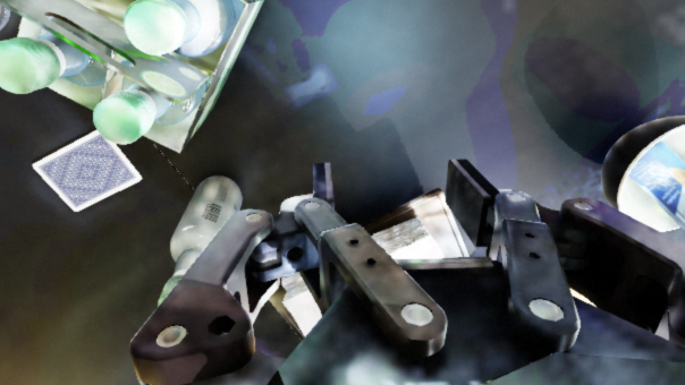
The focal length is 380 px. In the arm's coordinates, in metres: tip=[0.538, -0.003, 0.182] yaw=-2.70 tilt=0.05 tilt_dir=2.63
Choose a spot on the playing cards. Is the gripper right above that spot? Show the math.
Playing cards: at (87, 180)
Spot straight below the gripper: (342, 79)
Error right in the image ≈ -0.264 m
Error up in the image ≈ -0.091 m
Image right, in the arm's axes = (cos(yaw), sin(yaw)) = (cos(-2.70), sin(-2.70)) = (-0.904, -0.427)
Image up, in the arm's axes = (-sin(yaw), cos(yaw)) = (0.427, -0.904)
Move = error right × image right + error up × image up = -0.264 × (-0.904, -0.427) + (-0.091) × (0.427, -0.904) = (0.200, 0.195) m
New position = tip + move = (0.538, -0.003) + (0.200, 0.195) = (0.738, 0.192) m
Length of the move = √(0.200² + 0.195²) = 0.279 m
Lined up (within 0.02 m)? 0.279 ≥ 0.02, so no
